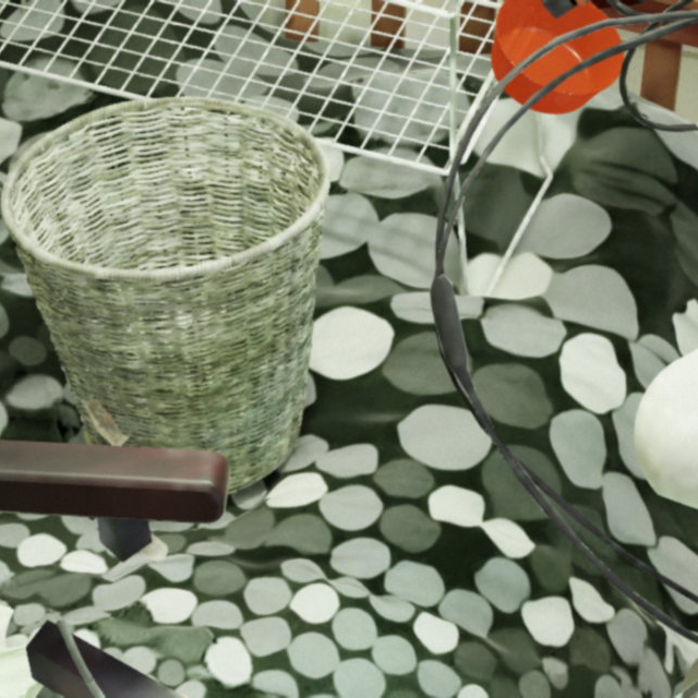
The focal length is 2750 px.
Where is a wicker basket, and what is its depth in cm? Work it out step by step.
Location: (248, 335)
Opposite edges: (25, 273), (313, 306)
Span in the image = √((313 - 25)² + (306 - 273)²) = 290 px
True span ≈ 24.7 cm
Depth = focal length · true span / span in the image = 2750 · 24.7 / 290 = 234.2 cm
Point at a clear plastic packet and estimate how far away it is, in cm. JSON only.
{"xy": [101, 426], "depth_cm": 235.3}
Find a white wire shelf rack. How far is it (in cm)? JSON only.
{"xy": [121, 93], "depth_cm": 259.8}
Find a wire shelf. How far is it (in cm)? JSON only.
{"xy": [452, 13], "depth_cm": 236.9}
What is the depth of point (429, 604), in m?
2.346
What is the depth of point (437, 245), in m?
1.793
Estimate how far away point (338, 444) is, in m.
2.456
